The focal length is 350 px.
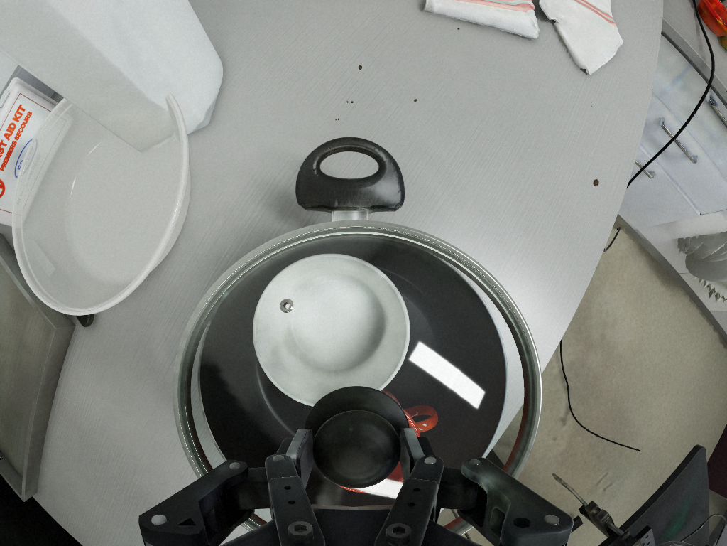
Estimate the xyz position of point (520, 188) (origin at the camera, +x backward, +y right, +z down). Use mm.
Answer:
(-360, 178, -96)

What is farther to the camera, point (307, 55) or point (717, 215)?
point (717, 215)

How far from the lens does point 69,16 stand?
0.132 metres

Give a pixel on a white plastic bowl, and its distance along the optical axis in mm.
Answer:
[73,235], 342 mm

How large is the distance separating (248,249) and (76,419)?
1.179 feet

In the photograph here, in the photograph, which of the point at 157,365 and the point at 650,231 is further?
the point at 650,231

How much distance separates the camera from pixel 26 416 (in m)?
0.325

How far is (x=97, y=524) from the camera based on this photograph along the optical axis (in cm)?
32.9

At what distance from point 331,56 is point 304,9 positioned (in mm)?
94

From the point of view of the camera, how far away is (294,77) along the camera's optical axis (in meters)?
0.357

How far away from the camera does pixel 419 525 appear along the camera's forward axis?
79 millimetres

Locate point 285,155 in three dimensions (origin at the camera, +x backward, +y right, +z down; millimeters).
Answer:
(-354, -84, -126)

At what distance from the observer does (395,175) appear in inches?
9.81

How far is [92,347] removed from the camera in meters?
0.340

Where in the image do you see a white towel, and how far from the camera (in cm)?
(593, 25), 35.5 cm

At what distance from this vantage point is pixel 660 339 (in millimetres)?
1322

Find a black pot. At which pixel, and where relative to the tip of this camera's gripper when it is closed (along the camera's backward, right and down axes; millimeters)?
(377, 190), offset (-75, 14, -152)

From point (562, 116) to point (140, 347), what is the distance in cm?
59.1

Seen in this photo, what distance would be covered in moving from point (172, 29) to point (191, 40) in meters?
0.037

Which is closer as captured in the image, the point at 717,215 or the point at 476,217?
the point at 476,217
